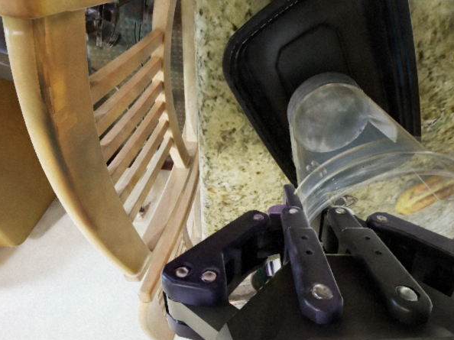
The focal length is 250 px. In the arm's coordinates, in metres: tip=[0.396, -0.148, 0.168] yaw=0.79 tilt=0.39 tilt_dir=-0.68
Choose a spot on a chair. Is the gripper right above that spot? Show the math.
Chair: at (58, 86)
Where the gripper would land: (276, 97)
Error right in the picture: about -0.199 m
Error up in the picture: about 0.041 m
Picture right, in the arm's axes = (cos(yaw), sin(yaw)) = (cos(0.79), sin(0.79)) = (0.704, 0.710)
Picture up, in the arm's axes = (-sin(yaw), cos(yaw)) = (-0.710, 0.704)
Move = error right * picture right + error up * picture up = -0.199 * (0.704, 0.710) + 0.041 * (-0.710, 0.704) = (-0.169, -0.112) m
New position = tip + move = (0.396, -0.148) + (-0.169, -0.112) = (0.227, -0.260) m
Distance to move = sqrt((-0.169)^2 + (-0.112)^2) = 0.203 m
Lined up (within 0.02 m)? 0.203 >= 0.02, so no
